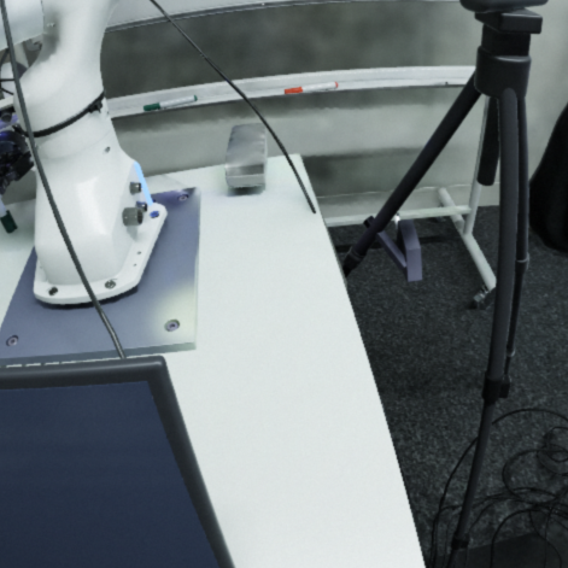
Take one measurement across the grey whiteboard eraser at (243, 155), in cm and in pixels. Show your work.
Real size ≈ 6.0 cm
Opposite edges: (226, 155), (267, 155)
Apparent size = 267 − 226 = 41 px
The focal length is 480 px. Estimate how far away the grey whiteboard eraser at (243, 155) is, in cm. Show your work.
Distance from the camera = focal length × real size / apparent size = 480 × 6.0 / 41 = 70.2 cm
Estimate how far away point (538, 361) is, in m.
1.197
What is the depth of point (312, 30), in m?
1.343
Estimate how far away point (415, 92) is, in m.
1.473
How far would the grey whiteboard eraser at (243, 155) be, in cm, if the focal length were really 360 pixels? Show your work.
Distance from the camera = focal length × real size / apparent size = 360 × 6.0 / 41 = 52.7 cm
